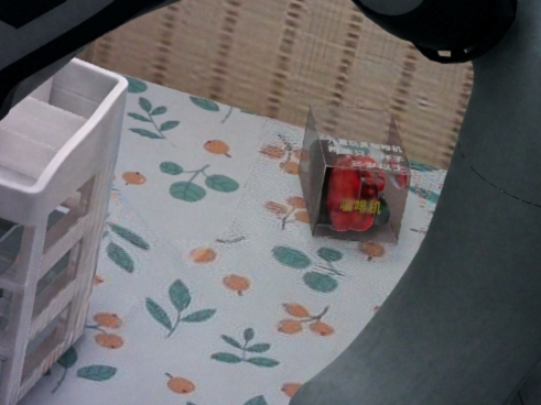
Camera-to-point (404, 57) range in m? Answer: Judging by eye, point (404, 57) is 2.77 m from the camera.
From where this photo was taken, how far away is the clear box seen at (372, 181) in m? Answer: The z-distance from the camera to the clear box seen at (372, 181) is 2.40 m.
Is point (29, 275) less than 3 m away from where the picture was taken? Answer yes or no. Answer: Yes
Please tell me the depth of point (420, 261) as seen from the camera. I need it in m. Answer: From the viewpoint of this photo, point (420, 261) is 1.57 m away.
Give me the depth of point (505, 156). I need it in m. Answer: Point (505, 156) has a depth from the camera of 1.49 m.
What is the direct line distance between the clear box seen at (372, 181) and point (112, 34) in m? Answer: The clear box seen at (372, 181) and point (112, 34) sit about 0.58 m from each other.
Kindly provide the distance between point (505, 156) and point (515, 124). I need it in m. Answer: A string stretched from point (505, 156) to point (515, 124) would measure 0.02 m.
How far does the camera sit from point (515, 124) in m? Answer: The range from the camera to point (515, 124) is 1.48 m.
